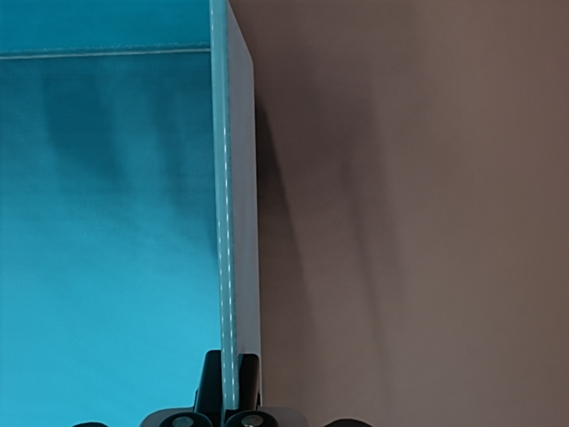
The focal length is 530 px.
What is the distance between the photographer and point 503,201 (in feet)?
0.752

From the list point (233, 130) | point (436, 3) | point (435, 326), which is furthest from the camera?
point (435, 326)

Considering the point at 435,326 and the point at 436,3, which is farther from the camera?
the point at 435,326

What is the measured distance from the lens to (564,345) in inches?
9.35

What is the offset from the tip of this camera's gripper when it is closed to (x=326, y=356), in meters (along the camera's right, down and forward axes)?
(0.035, 0.015, 0.090)

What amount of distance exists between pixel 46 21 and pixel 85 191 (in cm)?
7.3

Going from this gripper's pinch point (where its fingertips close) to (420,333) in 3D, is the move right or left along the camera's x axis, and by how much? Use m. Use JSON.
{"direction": "right", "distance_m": 0.077}

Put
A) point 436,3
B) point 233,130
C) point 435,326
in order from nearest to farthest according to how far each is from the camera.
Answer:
point 233,130, point 436,3, point 435,326

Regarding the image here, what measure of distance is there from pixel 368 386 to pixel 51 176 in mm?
169

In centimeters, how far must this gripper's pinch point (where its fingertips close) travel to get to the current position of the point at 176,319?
7.4

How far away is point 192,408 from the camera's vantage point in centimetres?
13.0

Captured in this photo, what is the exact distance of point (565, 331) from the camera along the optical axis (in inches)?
9.30

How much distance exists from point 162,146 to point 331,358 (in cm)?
12.3

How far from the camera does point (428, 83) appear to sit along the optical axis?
0.224m

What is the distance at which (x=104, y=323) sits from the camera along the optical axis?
0.230 meters

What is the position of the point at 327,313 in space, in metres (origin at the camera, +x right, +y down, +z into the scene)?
(0.020, 0.046, 0.245)

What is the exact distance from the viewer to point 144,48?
209 mm

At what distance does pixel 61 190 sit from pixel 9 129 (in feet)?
0.110

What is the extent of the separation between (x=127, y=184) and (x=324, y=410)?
0.139 meters

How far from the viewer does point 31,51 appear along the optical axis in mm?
214

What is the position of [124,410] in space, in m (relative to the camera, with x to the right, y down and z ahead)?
(-0.071, 0.087, 0.236)

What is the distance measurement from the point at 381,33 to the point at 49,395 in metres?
0.214

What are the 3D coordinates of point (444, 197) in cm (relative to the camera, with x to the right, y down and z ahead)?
(7.0, -0.7, 23.1)

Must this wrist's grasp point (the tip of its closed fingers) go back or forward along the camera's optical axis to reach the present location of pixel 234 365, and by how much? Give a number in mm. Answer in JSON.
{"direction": "back", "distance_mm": 37}

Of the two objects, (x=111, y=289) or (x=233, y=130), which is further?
(x=111, y=289)

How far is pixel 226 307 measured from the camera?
0.392 ft
